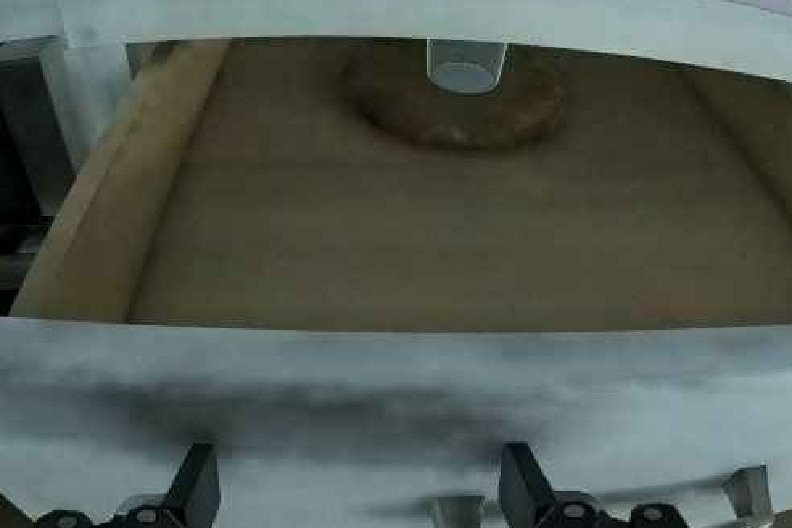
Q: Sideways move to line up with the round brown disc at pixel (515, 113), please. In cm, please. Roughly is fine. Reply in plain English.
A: The left/right displacement of the round brown disc relative to the tool tip is 12 cm to the right.
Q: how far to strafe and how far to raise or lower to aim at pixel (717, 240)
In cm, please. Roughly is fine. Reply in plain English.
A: To center pixel (717, 240) on the tool axis, the gripper moves 24 cm to the right and 4 cm up.
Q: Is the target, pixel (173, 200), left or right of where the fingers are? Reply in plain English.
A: With respect to the fingers, pixel (173, 200) is located on the left.
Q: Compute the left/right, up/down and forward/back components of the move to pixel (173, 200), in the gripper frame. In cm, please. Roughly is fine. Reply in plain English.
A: In the end effector's own frame, reaching pixel (173, 200) takes a move of 11 cm to the left, 6 cm up and 19 cm forward.
